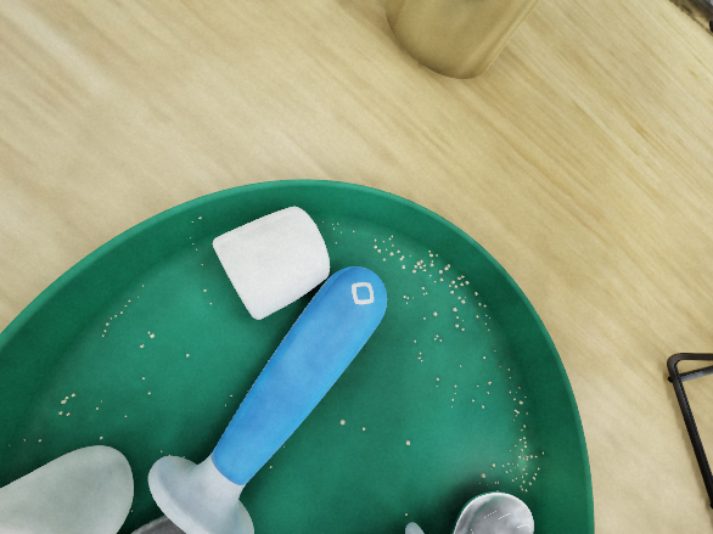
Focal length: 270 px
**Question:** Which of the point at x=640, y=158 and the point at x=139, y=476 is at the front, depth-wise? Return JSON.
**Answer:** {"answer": "point at x=139, y=476"}

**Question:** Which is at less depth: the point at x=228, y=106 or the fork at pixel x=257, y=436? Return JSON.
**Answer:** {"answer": "fork at pixel x=257, y=436"}

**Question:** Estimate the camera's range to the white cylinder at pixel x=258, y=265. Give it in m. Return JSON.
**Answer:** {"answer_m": 0.074}

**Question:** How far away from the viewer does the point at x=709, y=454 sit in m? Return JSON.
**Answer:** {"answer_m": 0.155}

